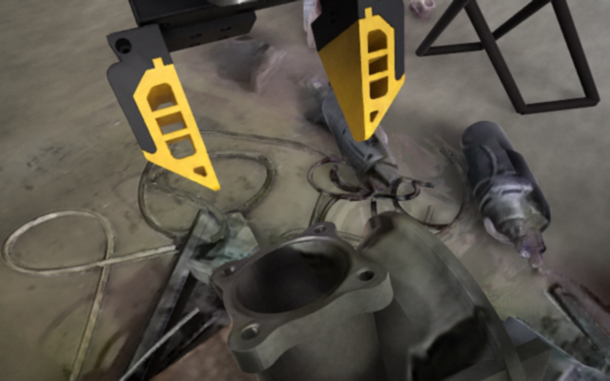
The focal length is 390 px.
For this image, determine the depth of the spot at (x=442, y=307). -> about 18.1 cm
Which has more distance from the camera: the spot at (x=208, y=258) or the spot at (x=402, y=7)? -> the spot at (x=208, y=258)
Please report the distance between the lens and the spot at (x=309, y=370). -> about 17.3 cm
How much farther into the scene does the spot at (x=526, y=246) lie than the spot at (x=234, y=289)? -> about 24.5 cm
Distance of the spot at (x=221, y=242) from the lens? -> about 46.7 cm
